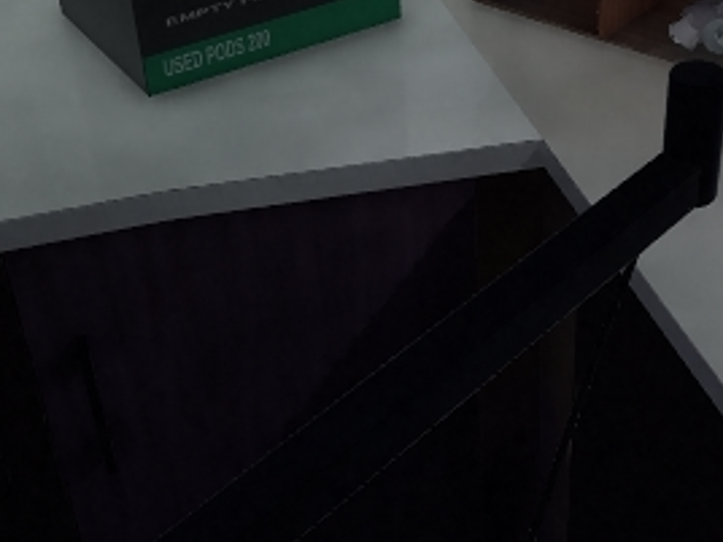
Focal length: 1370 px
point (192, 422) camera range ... 1.45 metres
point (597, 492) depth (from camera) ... 1.42 metres
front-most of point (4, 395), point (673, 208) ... Point (673, 208)
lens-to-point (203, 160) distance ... 1.31 metres
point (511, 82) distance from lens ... 1.40 metres
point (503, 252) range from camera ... 1.42 metres
